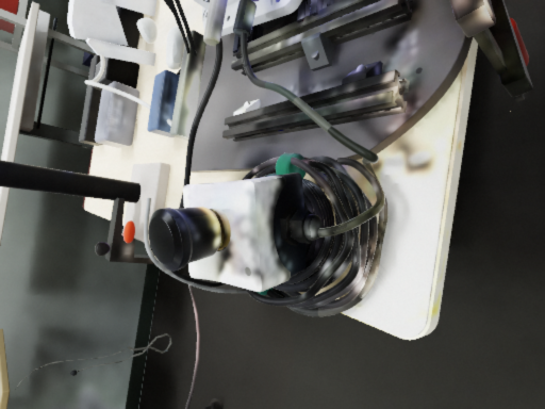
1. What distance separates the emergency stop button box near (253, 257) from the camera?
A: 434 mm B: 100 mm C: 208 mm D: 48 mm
C
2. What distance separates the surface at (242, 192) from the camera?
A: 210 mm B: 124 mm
A
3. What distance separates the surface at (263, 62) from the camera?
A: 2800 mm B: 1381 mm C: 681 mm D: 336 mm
D
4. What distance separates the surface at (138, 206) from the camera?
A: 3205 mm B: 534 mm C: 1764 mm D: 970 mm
B
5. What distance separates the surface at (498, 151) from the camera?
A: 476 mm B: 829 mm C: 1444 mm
B
